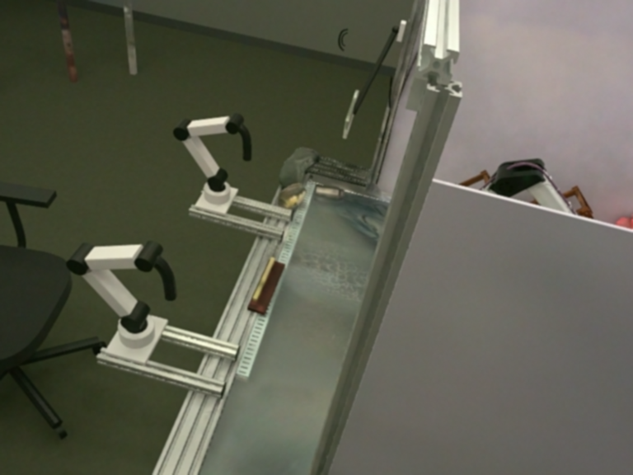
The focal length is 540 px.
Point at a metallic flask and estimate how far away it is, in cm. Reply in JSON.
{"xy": [337, 193], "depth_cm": 191.7}
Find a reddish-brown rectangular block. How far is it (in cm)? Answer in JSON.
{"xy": [257, 306], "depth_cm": 148.8}
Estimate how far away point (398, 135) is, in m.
1.85
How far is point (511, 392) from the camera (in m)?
0.66
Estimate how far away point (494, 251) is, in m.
0.54
